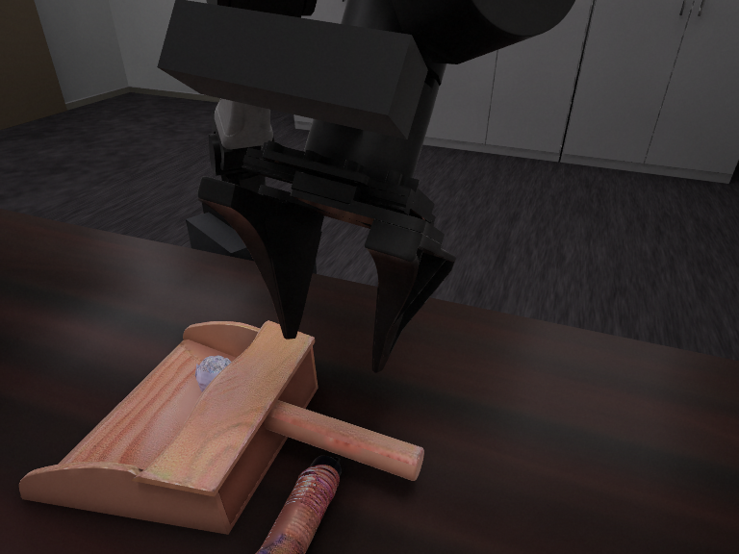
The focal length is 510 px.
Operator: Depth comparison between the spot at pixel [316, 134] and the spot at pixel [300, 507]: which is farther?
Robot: The spot at pixel [300, 507]
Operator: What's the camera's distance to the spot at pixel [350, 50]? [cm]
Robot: ~16.0 centimetres
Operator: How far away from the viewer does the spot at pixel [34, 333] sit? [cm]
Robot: ~54.7 centimetres
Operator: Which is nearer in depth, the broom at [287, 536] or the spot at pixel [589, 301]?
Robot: The broom at [287, 536]
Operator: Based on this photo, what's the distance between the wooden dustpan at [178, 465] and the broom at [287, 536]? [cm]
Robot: ~8.4 centimetres
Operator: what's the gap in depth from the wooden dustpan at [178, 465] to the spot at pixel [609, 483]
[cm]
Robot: ~6.4 centimetres
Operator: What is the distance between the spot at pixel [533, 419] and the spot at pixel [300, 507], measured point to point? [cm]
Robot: ~22.0 centimetres
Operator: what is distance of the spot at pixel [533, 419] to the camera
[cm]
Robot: ~45.1 centimetres
